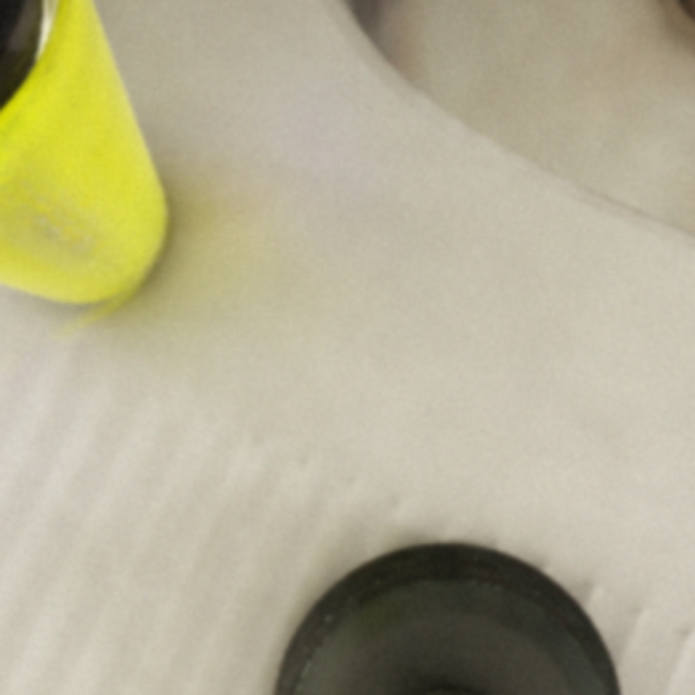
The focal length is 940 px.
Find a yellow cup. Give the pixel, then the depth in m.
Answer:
(22, 200), 0.191 m

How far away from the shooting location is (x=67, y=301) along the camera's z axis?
273 mm

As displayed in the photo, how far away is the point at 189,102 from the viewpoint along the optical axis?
0.290 m

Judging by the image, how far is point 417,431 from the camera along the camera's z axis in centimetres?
26.3

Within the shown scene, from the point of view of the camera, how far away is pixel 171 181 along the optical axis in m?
0.285

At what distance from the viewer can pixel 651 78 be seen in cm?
39.3

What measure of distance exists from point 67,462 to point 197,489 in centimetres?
3.8

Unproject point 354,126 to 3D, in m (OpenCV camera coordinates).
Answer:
(0.003, -0.064, 0.285)

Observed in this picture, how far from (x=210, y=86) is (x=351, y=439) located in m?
0.113

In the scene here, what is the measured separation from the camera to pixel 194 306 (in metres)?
0.276

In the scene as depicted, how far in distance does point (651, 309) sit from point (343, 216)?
0.303 ft

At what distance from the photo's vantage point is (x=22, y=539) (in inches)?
10.46

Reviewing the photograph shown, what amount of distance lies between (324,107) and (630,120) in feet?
0.522

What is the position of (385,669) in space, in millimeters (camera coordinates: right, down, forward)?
(9, 74, 208)

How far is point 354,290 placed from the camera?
27.4cm
